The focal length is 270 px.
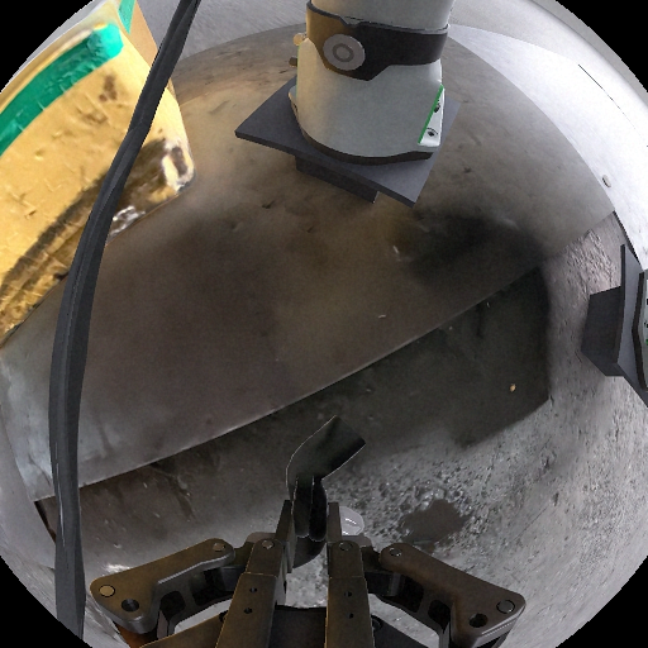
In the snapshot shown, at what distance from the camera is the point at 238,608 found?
0.043 m

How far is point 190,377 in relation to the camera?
1.092 ft

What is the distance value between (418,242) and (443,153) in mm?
207

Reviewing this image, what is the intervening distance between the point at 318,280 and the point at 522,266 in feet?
1.102

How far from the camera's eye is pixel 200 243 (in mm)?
363

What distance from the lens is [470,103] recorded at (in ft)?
1.404

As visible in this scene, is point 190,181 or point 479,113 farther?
point 479,113

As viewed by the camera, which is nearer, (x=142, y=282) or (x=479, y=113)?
(x=142, y=282)

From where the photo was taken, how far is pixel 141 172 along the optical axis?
276mm

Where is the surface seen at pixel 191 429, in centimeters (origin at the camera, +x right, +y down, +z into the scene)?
(-17.8, 14.2, 32.2)

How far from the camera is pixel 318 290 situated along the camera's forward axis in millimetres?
353

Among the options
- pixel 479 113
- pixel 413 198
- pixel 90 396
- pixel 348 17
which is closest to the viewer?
pixel 348 17

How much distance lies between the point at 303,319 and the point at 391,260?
0.145 meters

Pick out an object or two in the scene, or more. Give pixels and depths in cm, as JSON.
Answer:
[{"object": "bent dark strip", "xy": [306, 517], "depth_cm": 10.4}]

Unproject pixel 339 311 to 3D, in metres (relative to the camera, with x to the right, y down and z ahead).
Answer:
(0.020, -0.015, 0.349)

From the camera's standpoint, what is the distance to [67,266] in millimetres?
328

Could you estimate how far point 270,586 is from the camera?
0.177ft

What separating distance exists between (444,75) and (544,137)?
11.96 inches
